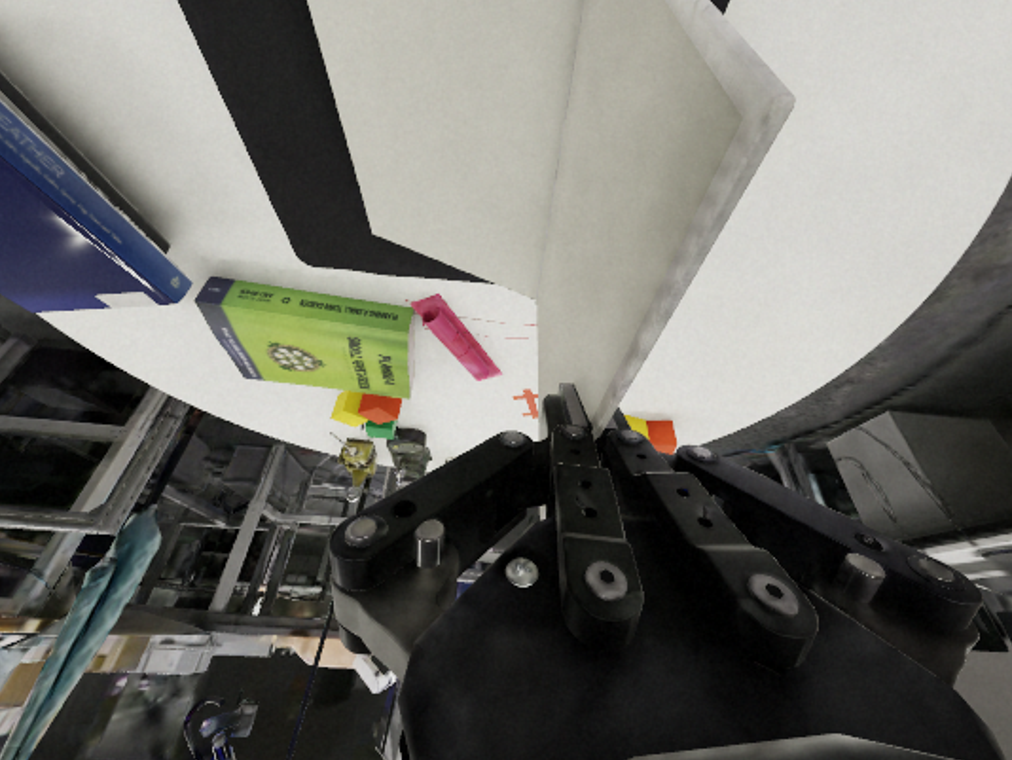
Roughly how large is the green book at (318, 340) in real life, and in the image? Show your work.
Physical size ≈ 26.3 cm
Endpoints: (206, 323), (414, 356)
Size in the image = √((414 − 206)² + (356 − 323)²) = 211 px
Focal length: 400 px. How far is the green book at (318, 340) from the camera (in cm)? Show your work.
Depth = focal length × physical size / size in the image = 400 × 26.3 / 211 = 49.9 cm
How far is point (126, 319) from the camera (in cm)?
58.1
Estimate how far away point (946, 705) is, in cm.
5.6
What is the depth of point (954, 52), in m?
0.28
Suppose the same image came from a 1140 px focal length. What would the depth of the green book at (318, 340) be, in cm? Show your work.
Depth = focal length × physical size / size in the image = 1140 × 26.3 / 211 = 142.1 cm
